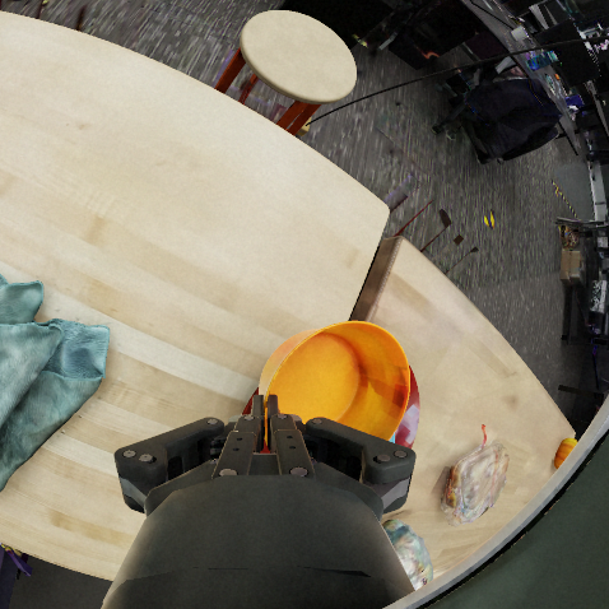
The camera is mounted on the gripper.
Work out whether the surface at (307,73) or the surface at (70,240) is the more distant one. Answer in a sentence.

That's the surface at (307,73).

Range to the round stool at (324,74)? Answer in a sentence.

I'd estimate 67.9 centimeters.

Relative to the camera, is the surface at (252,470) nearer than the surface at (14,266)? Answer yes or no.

Yes

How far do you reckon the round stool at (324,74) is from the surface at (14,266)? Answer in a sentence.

The distance is about 80.2 centimeters.

